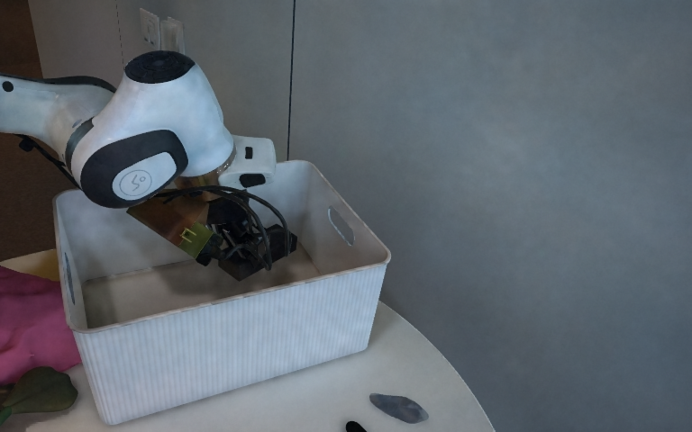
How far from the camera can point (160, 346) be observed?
24.67 inches

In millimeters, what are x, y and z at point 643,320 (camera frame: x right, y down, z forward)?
(427, 151, 814)

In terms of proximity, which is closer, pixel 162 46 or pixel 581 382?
pixel 581 382

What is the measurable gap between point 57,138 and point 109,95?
7.4cm

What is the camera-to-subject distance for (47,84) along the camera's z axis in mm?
631

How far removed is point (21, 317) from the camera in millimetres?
715

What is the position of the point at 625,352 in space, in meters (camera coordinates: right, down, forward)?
(0.420, 0.205, 0.851)

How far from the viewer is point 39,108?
62.2 centimetres

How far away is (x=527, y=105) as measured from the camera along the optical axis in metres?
0.85

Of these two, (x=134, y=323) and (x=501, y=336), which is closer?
(x=134, y=323)

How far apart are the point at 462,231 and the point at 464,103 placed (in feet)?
0.77

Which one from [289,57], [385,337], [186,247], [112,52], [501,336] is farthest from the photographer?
[112,52]

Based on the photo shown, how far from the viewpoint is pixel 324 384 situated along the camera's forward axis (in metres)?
0.75

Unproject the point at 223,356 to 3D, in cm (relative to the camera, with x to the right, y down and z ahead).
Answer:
(-14.6, 16.9, 68.1)

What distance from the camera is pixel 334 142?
1.24 metres

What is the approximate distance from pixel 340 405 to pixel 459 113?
51.5 cm

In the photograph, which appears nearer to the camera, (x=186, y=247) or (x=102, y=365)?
(x=102, y=365)

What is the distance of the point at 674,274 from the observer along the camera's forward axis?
29.98 inches

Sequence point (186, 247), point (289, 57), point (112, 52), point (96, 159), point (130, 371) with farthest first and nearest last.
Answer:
point (112, 52) → point (289, 57) → point (186, 247) → point (130, 371) → point (96, 159)

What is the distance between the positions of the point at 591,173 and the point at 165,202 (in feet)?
1.92

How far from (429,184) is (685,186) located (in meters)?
0.44

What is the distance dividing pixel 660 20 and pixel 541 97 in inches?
7.27

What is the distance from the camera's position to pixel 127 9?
6.116 ft
